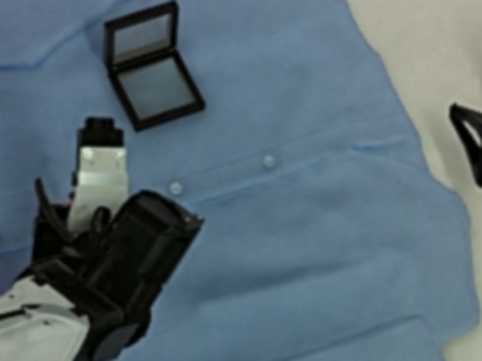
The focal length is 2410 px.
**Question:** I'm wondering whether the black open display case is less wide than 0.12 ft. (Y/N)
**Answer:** N

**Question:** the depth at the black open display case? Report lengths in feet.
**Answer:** about 7.3 ft

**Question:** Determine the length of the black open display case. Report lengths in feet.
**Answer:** about 0.3 ft

